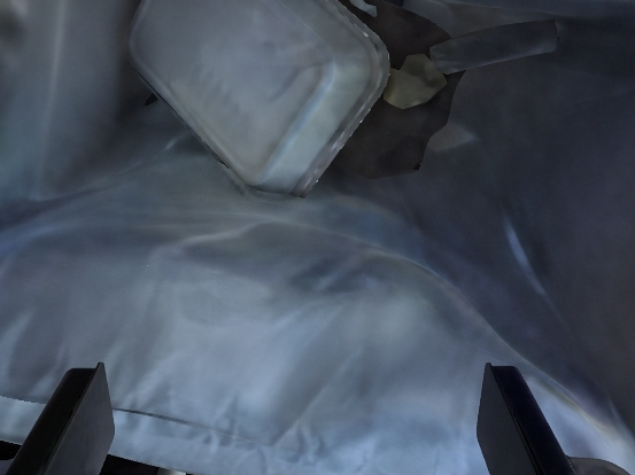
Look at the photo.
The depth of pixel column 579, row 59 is three hundred fifty-eight millimetres.
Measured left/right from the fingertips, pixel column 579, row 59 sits one hundred sixty-five millimetres right.
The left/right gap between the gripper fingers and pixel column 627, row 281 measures one hundred sixty-seven millimetres right.
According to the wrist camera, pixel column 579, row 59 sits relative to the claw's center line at forty-five millimetres up.
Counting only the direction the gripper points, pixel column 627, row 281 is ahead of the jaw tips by one hundred forty-six millimetres.
